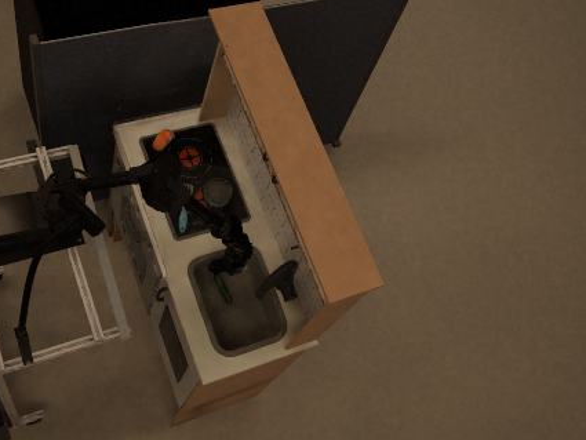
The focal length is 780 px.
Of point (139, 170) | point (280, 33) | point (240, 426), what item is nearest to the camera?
point (139, 170)

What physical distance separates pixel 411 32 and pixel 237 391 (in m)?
1.712

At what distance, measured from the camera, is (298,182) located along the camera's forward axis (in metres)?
1.443

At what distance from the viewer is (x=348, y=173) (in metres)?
2.790

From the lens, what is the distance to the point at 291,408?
2.407 m

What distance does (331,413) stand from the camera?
2.433 metres

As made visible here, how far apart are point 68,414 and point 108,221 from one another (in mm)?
580

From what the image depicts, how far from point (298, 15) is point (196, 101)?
0.394 metres

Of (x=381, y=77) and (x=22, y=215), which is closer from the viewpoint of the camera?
(x=22, y=215)

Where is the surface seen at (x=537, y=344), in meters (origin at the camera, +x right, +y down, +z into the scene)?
(0.851, 0.432, 2.708)

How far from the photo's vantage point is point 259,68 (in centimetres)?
152.2

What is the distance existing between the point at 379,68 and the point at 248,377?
152.7 centimetres

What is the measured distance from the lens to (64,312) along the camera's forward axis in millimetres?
2351

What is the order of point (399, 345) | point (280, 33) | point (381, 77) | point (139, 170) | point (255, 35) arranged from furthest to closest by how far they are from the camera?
point (381, 77)
point (399, 345)
point (280, 33)
point (255, 35)
point (139, 170)

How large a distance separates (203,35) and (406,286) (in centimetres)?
117.4

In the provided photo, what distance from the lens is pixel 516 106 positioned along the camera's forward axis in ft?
10.201

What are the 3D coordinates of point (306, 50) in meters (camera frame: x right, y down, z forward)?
(0.039, -0.484, 2.200)

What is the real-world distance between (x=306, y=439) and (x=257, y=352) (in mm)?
748

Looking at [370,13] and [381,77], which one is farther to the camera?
[381,77]

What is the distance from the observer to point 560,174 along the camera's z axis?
9.939ft

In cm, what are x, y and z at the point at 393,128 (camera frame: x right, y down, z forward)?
(38.0, -34.4, 291.6)

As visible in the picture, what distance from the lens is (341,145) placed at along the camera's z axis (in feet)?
9.281

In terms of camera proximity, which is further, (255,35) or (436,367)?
(436,367)
